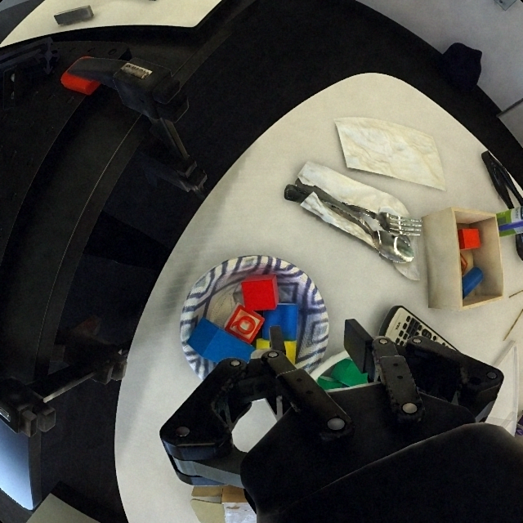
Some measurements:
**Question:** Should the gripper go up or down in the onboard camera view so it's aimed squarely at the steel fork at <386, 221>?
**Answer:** up

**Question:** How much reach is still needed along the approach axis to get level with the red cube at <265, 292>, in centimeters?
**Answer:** 7.3

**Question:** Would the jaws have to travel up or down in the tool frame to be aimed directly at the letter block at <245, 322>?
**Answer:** down

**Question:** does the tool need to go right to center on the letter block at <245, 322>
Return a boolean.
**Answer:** false

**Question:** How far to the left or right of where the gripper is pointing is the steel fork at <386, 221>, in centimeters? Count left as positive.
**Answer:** -13.2

